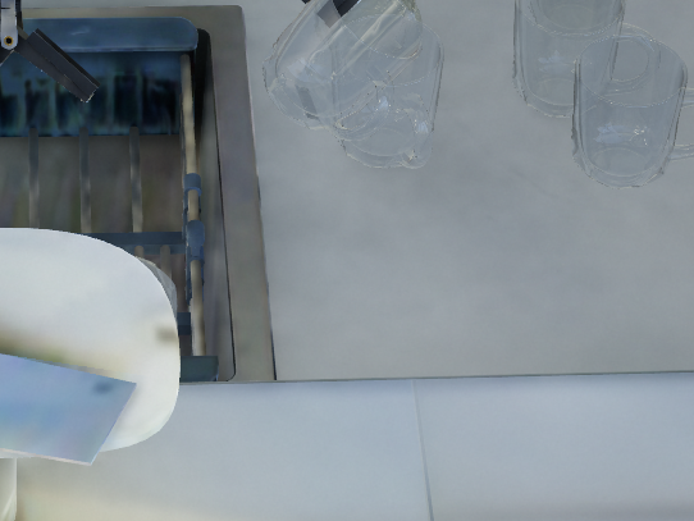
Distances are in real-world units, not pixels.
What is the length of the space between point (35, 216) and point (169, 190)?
0.523ft

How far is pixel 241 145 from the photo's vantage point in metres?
2.436

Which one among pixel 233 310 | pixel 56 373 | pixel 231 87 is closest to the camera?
pixel 56 373

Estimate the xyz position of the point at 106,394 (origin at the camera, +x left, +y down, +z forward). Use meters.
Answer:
(0.127, 0.071, 1.890)

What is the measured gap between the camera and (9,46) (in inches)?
88.15

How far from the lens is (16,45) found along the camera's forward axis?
224.1 centimetres

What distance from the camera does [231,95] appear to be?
2.474 meters

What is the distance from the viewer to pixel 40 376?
189.7cm

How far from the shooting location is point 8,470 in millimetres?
1914

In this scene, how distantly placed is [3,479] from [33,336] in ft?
0.259

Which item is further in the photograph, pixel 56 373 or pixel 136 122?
pixel 136 122

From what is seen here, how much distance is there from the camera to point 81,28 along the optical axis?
8.251 ft

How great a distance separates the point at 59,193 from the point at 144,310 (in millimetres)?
684

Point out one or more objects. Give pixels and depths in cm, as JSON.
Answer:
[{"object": "clear mug", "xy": [310, 86], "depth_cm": 223.8}, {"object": "white cutting board", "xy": [28, 280], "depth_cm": 195.4}]

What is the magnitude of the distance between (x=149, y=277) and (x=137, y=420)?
0.110 meters

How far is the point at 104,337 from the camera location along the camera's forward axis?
1.925 metres

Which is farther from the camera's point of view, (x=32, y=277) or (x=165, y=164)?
(x=165, y=164)

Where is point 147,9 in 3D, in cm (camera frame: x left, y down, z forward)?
(14.2, -17.8, 253.7)
